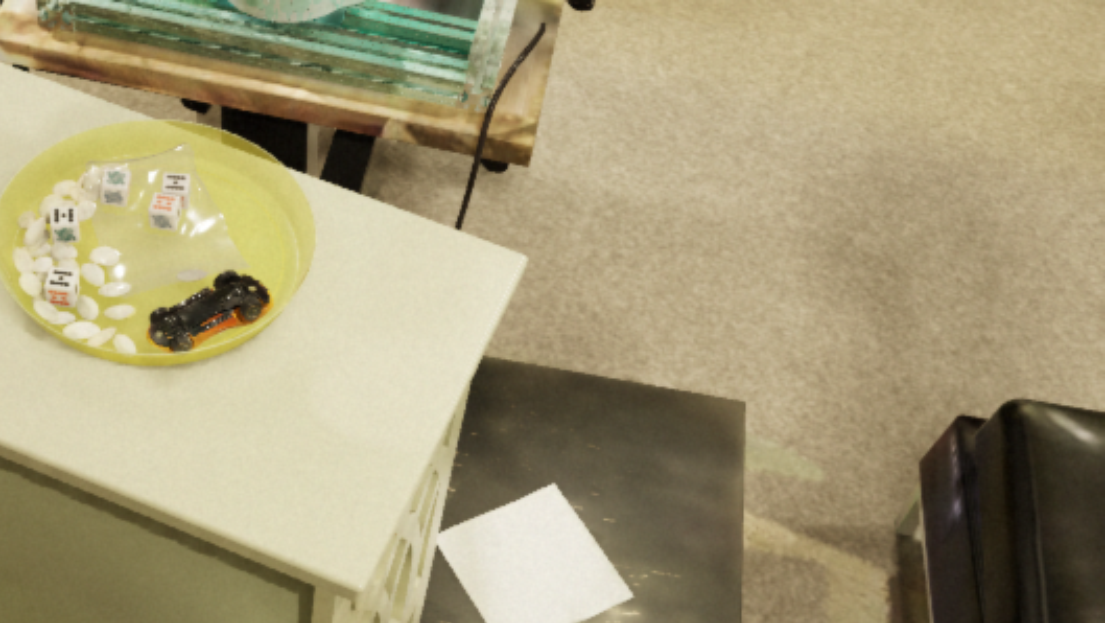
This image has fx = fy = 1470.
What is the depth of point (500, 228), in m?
2.48
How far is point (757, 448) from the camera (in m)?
2.26
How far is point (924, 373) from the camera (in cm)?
239.8
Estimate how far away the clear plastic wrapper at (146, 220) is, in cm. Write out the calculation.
Real size ≈ 7.1 cm
Edge pixels: (96, 232), (214, 204)
Apparent size = √((214 − 96)² + (232 − 204)²) = 121 px
Distance from the camera = focal length × real size / apparent size = 1470 × 7.1 / 121 = 86.3 cm
